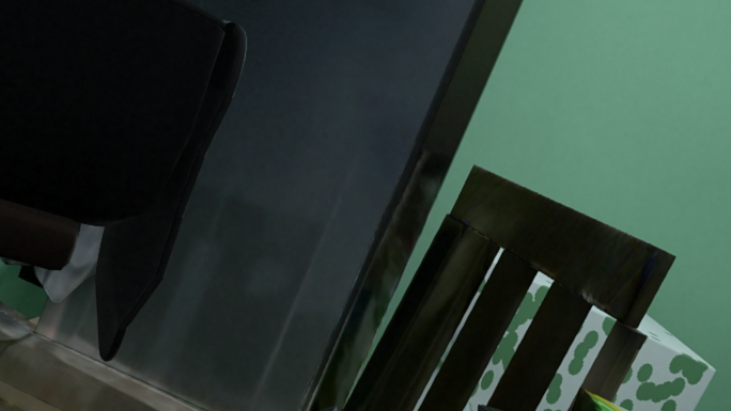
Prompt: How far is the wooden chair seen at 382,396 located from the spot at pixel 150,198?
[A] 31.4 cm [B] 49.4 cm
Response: B

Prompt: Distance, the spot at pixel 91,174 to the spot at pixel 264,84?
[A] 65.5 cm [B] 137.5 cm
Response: A

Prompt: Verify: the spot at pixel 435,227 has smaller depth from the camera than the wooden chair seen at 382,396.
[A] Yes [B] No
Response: B

